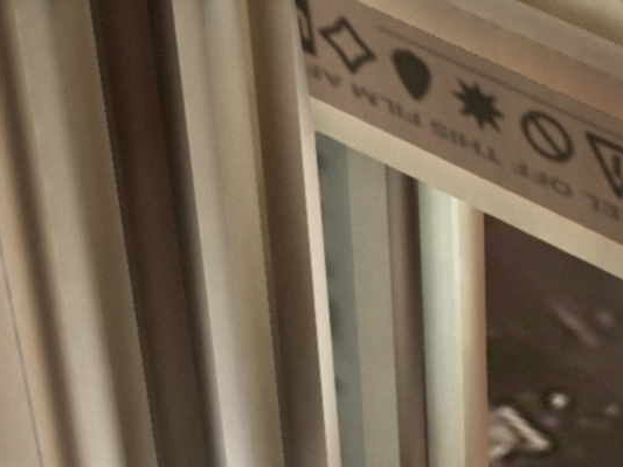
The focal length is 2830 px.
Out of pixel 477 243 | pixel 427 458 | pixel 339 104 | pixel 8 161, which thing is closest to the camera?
pixel 8 161

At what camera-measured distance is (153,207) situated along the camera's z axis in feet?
1.366

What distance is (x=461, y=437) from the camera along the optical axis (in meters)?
0.613

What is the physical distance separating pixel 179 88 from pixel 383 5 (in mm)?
61

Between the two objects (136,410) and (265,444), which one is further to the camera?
(265,444)

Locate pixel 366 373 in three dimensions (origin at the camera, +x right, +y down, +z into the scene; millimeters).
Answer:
(11, 29, 578)

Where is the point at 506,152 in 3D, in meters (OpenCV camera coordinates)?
(0.033, -0.014, 0.471)

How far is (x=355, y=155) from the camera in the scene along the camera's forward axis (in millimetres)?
539

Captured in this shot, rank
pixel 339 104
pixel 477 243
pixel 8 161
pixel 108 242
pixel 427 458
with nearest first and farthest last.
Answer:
pixel 8 161 → pixel 108 242 → pixel 339 104 → pixel 477 243 → pixel 427 458

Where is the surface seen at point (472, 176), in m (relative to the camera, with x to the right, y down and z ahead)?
(0.028, -0.010, 0.483)

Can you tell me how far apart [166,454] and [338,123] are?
81mm

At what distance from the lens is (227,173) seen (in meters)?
0.459

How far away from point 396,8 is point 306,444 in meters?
0.081

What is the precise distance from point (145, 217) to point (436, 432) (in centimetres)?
21.8

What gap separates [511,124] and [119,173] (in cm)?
8.5

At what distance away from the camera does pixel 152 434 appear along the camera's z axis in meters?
0.450

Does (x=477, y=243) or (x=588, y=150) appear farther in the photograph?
(x=477, y=243)

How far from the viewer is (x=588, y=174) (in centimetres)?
46.0

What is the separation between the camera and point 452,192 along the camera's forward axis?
49.0 centimetres

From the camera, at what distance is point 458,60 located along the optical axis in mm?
463

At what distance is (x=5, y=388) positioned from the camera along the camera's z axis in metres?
0.404

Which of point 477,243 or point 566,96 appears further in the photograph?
point 477,243

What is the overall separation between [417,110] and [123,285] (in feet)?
0.247
